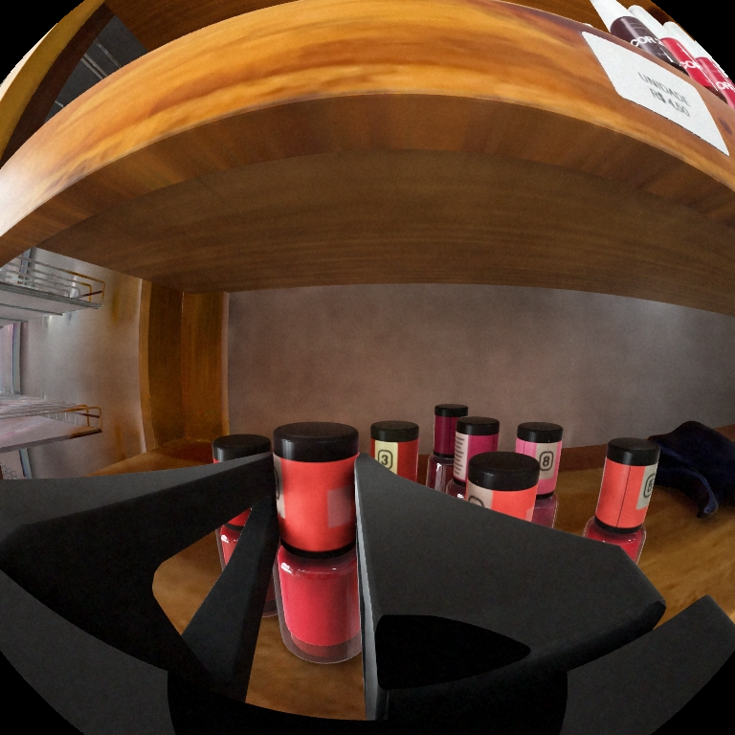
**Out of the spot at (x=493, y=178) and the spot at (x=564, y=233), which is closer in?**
the spot at (x=493, y=178)

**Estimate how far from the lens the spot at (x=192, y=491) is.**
3.9 cm

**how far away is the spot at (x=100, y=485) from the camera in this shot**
2.8 cm

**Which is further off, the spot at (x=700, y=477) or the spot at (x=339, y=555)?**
the spot at (x=700, y=477)

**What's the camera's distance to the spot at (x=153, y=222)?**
15.9 cm

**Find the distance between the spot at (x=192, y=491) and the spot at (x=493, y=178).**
16.7 cm

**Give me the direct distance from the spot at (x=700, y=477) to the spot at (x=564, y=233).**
21.0 cm

